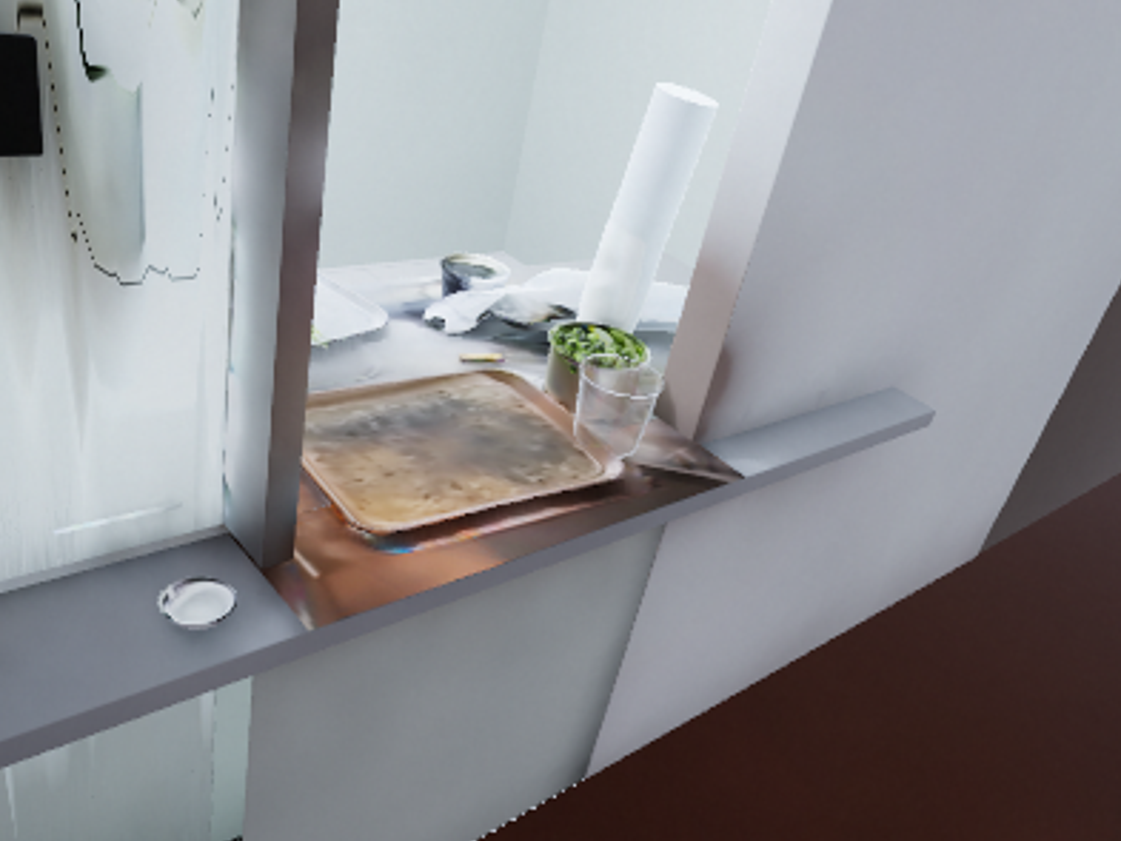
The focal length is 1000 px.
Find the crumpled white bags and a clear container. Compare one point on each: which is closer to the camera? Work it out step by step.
Crumpled white bags: pixel (546, 300), depth ≈ 181.4 cm
Clear container: pixel (594, 409), depth ≈ 153.2 cm
Compare the depths: 153.2 < 181.4
Answer: clear container
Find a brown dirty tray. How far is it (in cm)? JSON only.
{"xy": [509, 440], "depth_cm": 154.6}
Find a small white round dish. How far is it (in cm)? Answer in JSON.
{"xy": [192, 605], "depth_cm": 109.7}
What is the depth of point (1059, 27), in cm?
176.9
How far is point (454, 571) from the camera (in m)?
1.252
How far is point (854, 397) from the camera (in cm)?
200.6
